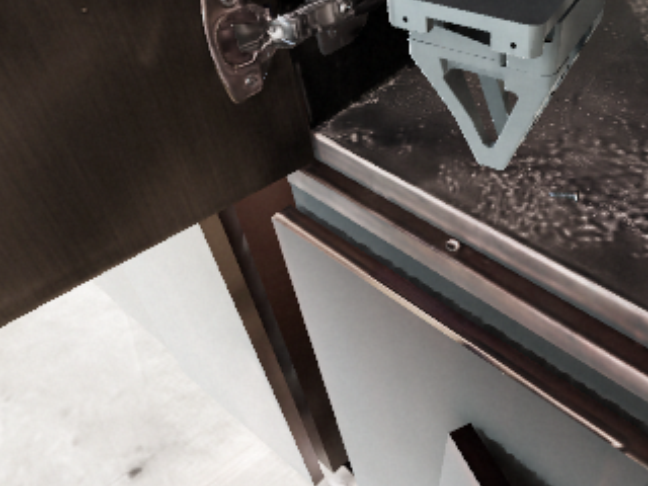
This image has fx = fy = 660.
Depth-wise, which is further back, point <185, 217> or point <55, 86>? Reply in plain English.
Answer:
Point <185, 217> lies farther out.
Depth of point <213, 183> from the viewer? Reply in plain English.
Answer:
Somewhere near 39.1 centimeters.
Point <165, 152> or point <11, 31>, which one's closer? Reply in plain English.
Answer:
Point <11, 31> is closest.
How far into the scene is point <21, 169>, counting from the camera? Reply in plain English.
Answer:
Roughly 33.0 centimeters from the viewpoint.
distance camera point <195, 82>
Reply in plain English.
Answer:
Close to 35.1 centimeters.
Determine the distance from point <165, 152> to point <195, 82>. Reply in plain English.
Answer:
Around 4.1 centimeters.
